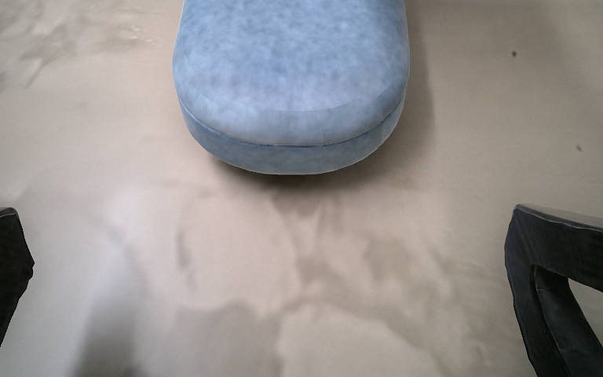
**How much lateral travel brings the tool tip in line with the surface at (x=388, y=113)?**
2.7 centimetres to the right.

**Would the tool's pointing direction hit within 4 centimetres of the surface at (x=0, y=141)?**
Nope

**lateral/vertical alignment correction for the surface at (x=383, y=286)**
Translate 2.6 centimetres to the right and 2.3 centimetres down.

**How far ahead, along the approach direction, is the surface at (x=383, y=286) from the gripper fingers?**
1.6 centimetres from the fingertips.

